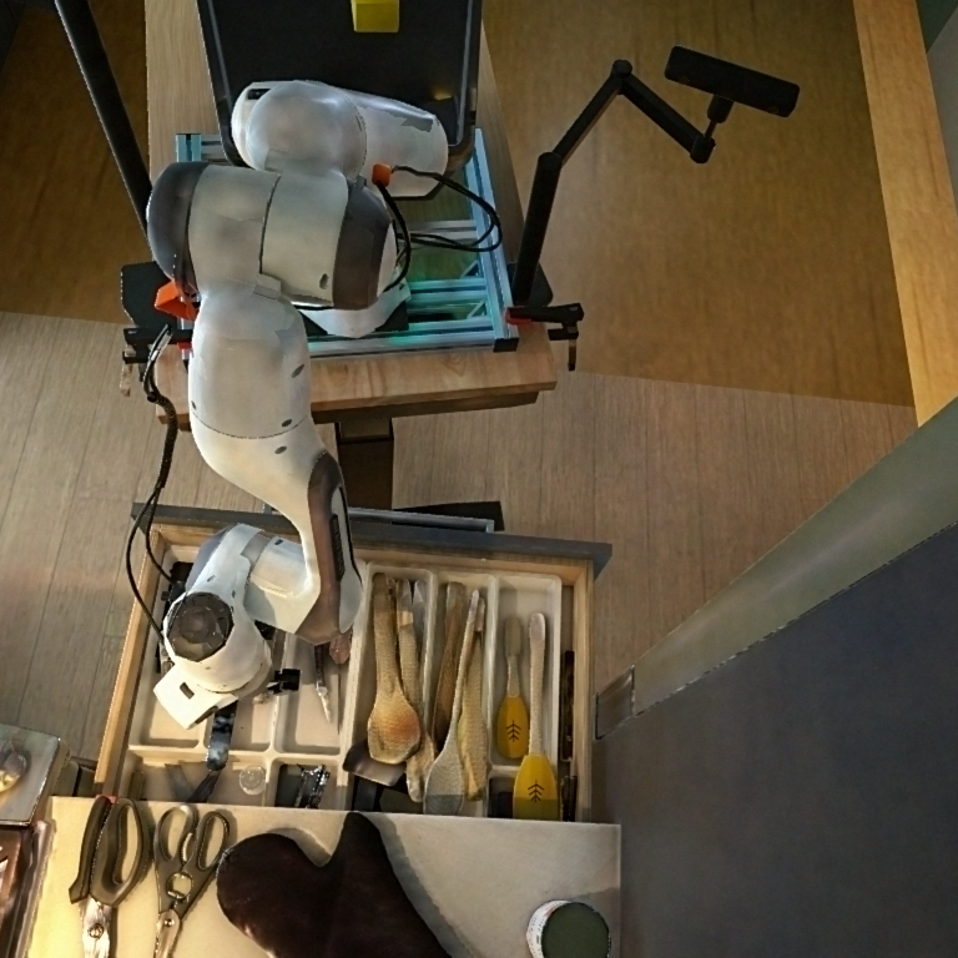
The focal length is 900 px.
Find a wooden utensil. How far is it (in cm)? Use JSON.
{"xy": [474, 762], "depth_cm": 120.3}
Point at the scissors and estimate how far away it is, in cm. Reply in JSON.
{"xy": [101, 880], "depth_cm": 99.1}
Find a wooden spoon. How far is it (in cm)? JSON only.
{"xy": [449, 778], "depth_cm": 118.6}
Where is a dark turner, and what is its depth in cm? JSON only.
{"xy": [367, 767], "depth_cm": 116.7}
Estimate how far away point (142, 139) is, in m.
2.527
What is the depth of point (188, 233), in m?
0.767
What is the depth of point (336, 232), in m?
0.777
